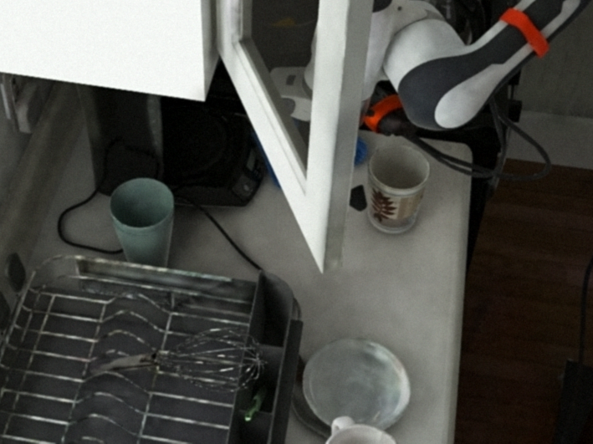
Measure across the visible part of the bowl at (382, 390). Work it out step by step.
Actual size ≈ 13.8 cm
Edges: (302, 380), (410, 385)
Size in pixels = √((410 − 302)² + (385 − 380)²) = 108 px
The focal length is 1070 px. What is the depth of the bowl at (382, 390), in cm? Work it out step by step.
Depth = focal length × actual size / size in pixels = 1070 × 13.8 / 108 = 136.7 cm
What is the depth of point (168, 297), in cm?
146.0
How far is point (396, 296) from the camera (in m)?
1.518
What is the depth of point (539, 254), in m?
2.666
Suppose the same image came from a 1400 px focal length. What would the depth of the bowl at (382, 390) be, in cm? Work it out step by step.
Depth = focal length × actual size / size in pixels = 1400 × 13.8 / 108 = 178.9 cm
